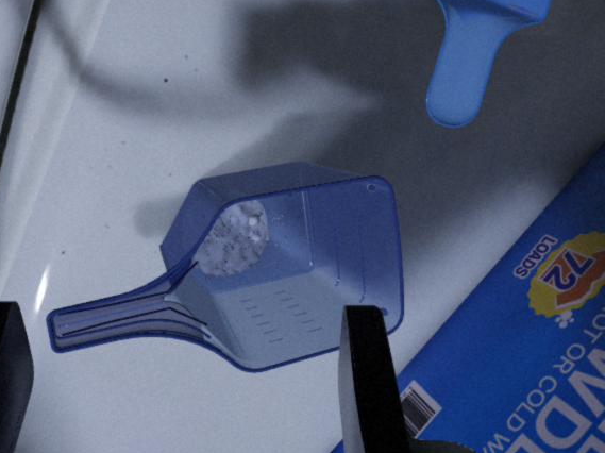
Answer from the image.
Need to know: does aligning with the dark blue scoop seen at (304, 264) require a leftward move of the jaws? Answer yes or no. No
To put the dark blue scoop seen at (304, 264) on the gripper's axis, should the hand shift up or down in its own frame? Down
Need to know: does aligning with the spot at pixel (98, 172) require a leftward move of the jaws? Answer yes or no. Yes
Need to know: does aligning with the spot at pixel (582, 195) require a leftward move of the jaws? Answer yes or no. No
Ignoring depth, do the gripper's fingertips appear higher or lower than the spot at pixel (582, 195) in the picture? Lower
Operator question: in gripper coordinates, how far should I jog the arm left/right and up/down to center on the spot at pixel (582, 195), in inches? 6.6in right, then 4.3in down
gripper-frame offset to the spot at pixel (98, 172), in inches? 2.2in left, then 2.8in down, then 6.0in forward
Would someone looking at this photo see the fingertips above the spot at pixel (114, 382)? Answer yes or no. Yes
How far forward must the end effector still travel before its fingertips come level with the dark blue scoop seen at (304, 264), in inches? Approximately 6.2in
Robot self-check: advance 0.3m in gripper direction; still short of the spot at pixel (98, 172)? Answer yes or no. No
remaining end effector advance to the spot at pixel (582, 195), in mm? Approximately 189mm
